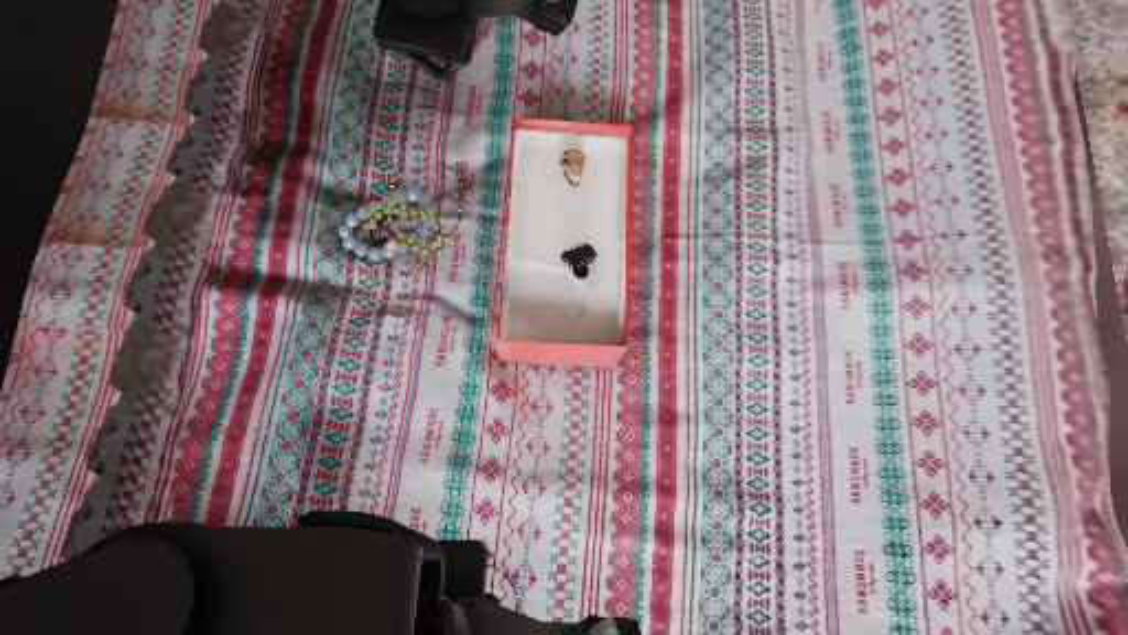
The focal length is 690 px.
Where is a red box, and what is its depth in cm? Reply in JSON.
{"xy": [558, 329], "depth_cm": 51.5}
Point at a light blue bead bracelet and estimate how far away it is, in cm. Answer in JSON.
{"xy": [360, 214], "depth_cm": 56.0}
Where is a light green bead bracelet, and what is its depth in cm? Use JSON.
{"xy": [441, 219], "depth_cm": 56.7}
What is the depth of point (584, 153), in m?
0.562
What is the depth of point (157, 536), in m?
0.233
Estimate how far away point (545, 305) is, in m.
0.520
